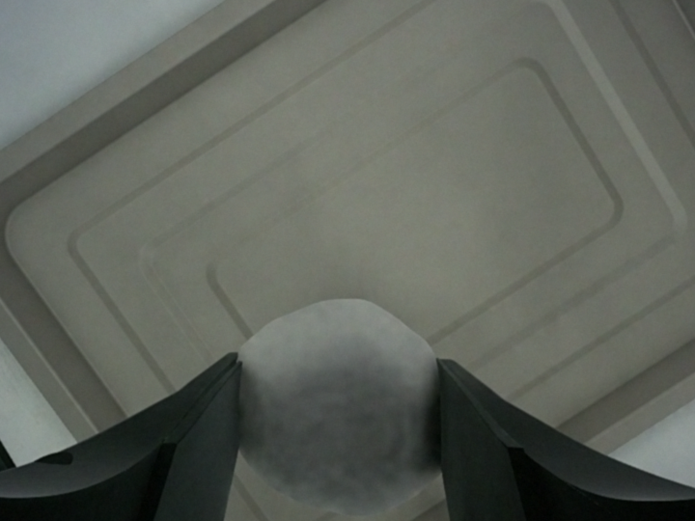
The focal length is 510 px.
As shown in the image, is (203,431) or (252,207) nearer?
(203,431)

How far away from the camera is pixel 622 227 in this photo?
234mm

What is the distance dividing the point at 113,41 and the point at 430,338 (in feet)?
0.638

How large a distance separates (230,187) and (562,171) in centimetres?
15.1

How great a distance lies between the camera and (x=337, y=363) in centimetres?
12.8

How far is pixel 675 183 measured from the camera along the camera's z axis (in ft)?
0.757

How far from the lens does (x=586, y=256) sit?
23.4 centimetres

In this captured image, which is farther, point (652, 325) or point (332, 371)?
point (652, 325)

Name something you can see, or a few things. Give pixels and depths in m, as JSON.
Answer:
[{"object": "white dough ball", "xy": [321, 418], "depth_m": 0.126}]

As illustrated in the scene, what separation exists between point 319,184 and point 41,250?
12.9 centimetres

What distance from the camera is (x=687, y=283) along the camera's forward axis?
236 millimetres

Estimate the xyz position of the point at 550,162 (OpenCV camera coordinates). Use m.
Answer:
(0.093, -0.045, 0.229)

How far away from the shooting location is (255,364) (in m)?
0.133

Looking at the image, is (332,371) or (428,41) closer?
(332,371)

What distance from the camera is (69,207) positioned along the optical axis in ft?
0.751

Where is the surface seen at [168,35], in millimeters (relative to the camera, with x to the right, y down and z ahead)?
(-79, -99, 224)

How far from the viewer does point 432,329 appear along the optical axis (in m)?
0.235

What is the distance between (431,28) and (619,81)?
8.8 centimetres
